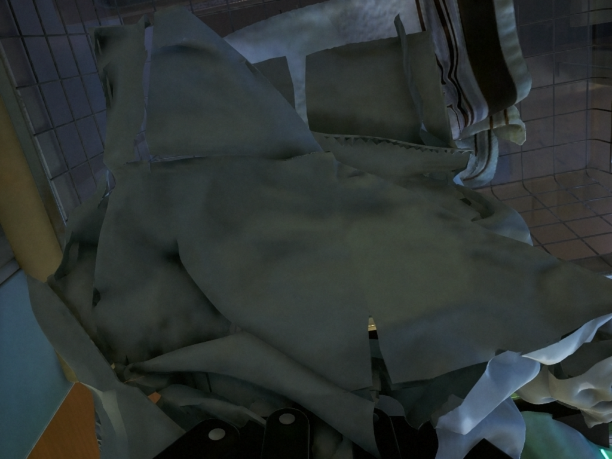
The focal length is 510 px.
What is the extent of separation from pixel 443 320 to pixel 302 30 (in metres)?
0.41

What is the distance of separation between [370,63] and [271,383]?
0.21m

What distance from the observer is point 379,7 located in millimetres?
475

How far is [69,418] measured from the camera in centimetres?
153.9

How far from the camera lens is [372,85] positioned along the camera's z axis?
0.29 meters

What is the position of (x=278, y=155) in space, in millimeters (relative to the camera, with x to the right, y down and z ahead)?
(-10, -28, 192)

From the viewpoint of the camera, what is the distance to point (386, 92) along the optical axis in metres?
0.28

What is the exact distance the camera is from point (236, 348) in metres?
0.16

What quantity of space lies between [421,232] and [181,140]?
9.1cm

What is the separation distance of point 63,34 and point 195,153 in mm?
297

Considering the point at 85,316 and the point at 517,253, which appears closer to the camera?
the point at 517,253

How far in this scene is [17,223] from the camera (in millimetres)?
376

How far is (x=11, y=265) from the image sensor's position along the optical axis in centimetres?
38.1

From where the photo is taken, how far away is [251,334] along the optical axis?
0.529 feet

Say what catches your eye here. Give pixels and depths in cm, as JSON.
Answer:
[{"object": "light grey cloth", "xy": [343, 198], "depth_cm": 17.5}]

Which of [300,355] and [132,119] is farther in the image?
[132,119]

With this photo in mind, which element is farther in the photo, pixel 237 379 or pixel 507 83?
pixel 507 83

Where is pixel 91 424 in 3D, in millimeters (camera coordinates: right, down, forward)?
(-651, 593, 1550)
